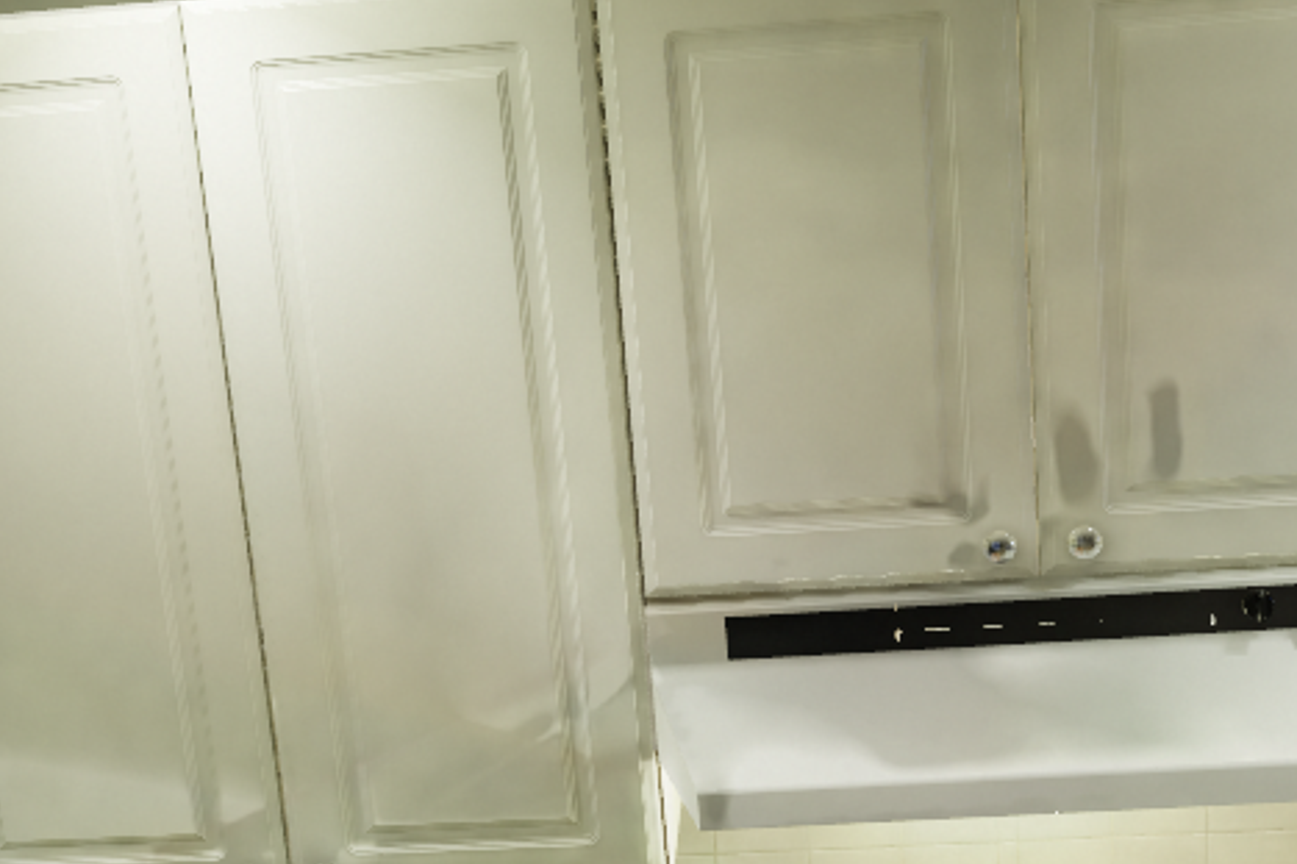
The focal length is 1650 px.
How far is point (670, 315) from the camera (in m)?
1.540
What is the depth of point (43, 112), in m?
1.538
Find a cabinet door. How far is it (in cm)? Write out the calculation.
Location: (479, 537)
Opposite edges: (241, 462), (627, 429)
Size in pixels = sqrt((627 - 241)**2 + (462 - 429)**2) = 387 px
Actual size ~ 37.4 cm
Depth = focal length * actual size / size in pixels = 1650 * 37.4 / 387 = 159.5 cm
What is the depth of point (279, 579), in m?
1.608
